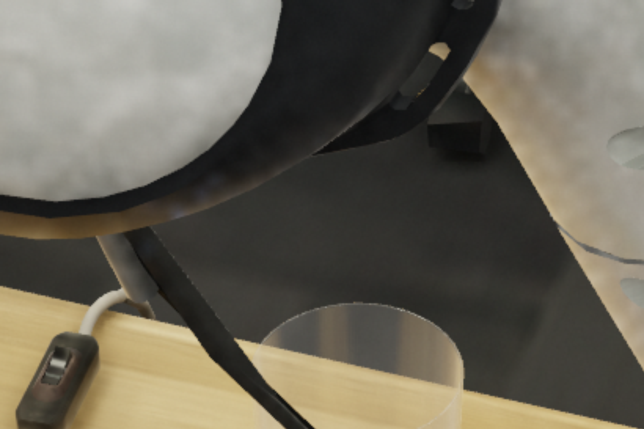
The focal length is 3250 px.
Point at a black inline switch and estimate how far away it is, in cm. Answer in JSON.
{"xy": [76, 370], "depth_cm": 145.3}
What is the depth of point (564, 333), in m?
2.635
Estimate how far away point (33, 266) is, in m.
2.706
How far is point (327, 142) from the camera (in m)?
0.509
